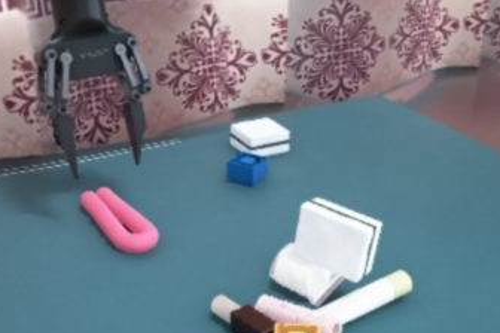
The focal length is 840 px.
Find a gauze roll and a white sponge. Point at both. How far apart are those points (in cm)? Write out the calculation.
Gauze roll: pixel (302, 278), depth: about 66.5 cm
White sponge: pixel (335, 228), depth: about 64.0 cm
Difference across the image: about 4.6 cm
Depth difference = 66.5 - 64.0 = 2.5 cm
Distance = sqrt(difference across the image^2 + depth difference^2) = sqrt(4.6^2 + 2.5^2) = 5.2 cm
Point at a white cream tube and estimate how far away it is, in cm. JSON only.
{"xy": [378, 295], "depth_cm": 65.8}
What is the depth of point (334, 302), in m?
0.658
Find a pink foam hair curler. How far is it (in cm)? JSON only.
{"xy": [145, 240], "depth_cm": 74.4}
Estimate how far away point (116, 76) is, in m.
0.789
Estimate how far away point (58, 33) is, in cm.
73.9
